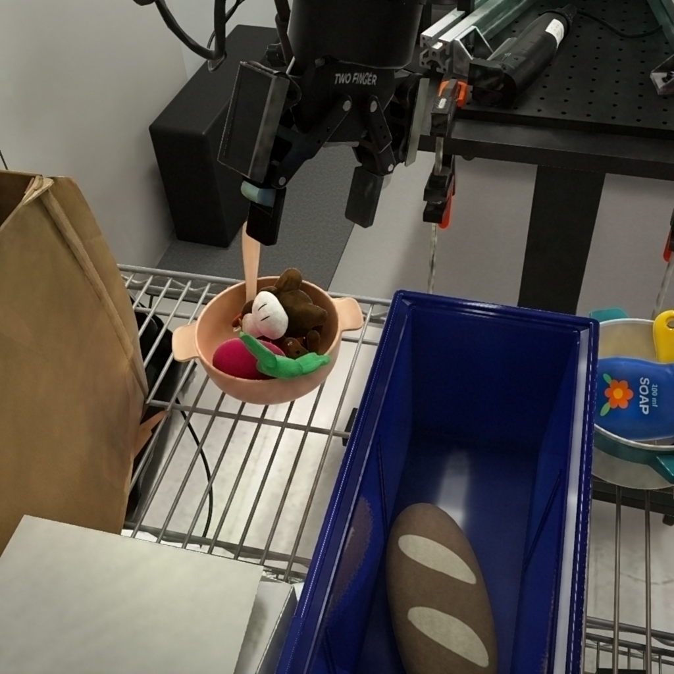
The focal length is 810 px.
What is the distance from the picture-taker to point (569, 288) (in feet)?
3.49

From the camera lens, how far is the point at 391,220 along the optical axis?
200.1 centimetres

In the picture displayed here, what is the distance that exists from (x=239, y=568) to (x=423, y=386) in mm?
253

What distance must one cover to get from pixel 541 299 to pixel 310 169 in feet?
3.91

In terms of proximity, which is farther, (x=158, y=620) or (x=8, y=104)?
(x=8, y=104)

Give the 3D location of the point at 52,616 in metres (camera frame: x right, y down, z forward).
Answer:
(-0.136, 0.134, 0.389)

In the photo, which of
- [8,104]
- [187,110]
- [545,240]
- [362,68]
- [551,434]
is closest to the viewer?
[362,68]

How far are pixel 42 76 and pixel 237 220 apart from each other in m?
0.64

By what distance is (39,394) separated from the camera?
52.3cm

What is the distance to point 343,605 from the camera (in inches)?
17.60

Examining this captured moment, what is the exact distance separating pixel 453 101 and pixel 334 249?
1.07 meters

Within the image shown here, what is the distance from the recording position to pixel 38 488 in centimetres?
51.2

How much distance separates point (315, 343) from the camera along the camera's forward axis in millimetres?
669

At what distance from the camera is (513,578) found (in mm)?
544

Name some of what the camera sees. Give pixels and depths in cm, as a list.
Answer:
- brown doll (285, 315): 65.7 cm
- magenta beet plush (243, 359): 61.9 cm

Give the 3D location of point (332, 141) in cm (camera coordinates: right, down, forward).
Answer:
(-0.3, -11.7, 48.8)

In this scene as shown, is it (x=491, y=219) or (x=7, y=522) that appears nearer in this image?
(x=7, y=522)

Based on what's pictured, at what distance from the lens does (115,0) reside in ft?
5.30
